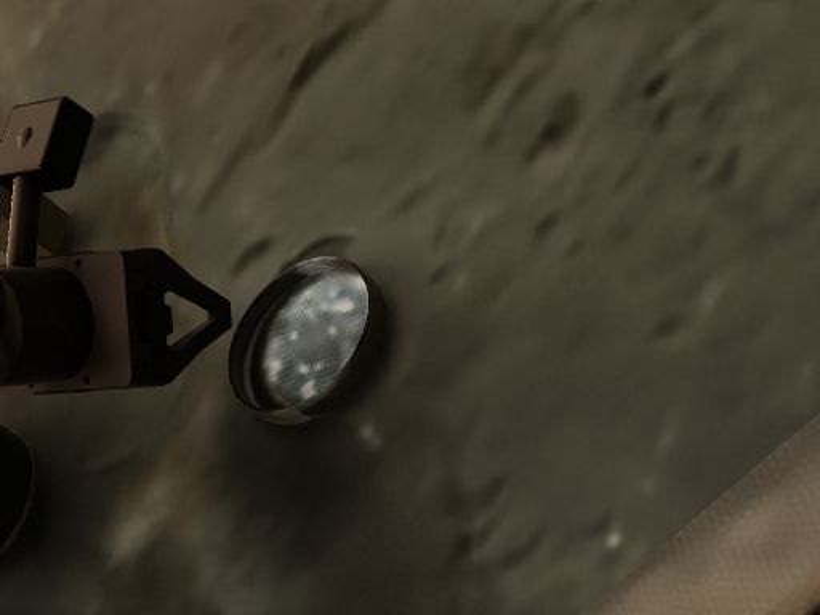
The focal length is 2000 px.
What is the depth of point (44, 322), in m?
0.933
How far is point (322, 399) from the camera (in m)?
1.010
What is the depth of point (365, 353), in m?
1.011
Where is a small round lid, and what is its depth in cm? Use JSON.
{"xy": [324, 351], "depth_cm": 103.6}
